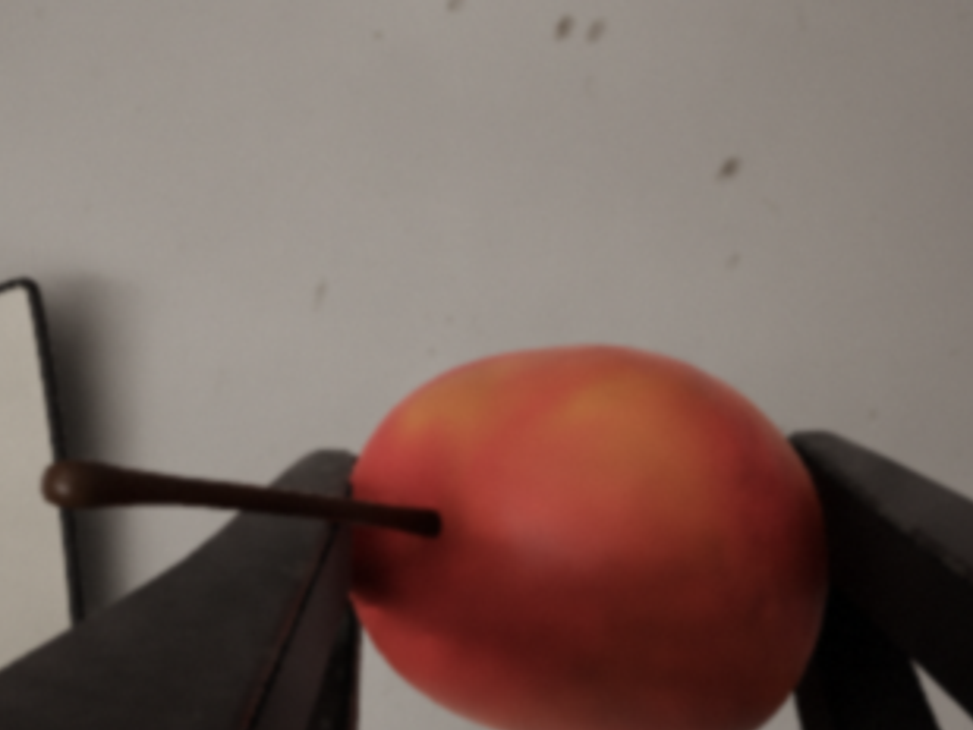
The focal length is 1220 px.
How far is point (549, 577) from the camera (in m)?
0.084
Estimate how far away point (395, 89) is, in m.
0.412
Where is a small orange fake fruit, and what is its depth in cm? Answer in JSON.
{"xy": [530, 608], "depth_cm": 8.5}
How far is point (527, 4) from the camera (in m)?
0.421
